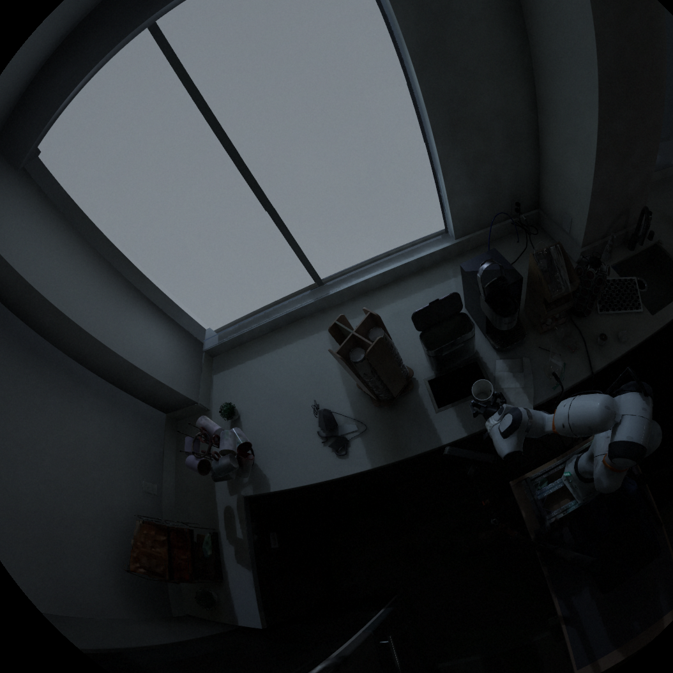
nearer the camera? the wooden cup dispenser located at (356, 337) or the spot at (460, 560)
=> the wooden cup dispenser located at (356, 337)
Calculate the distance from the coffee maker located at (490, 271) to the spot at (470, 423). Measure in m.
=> roughly 0.670 m
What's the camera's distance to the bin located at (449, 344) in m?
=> roughly 1.193 m
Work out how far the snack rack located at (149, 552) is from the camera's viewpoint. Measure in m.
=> roughly 1.001 m
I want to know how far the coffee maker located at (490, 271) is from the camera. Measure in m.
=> roughly 1.153 m
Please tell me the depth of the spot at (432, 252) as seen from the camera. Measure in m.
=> roughly 1.652 m
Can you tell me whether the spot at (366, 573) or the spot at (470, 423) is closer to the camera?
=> the spot at (470, 423)
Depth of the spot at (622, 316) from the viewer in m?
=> roughly 1.026 m
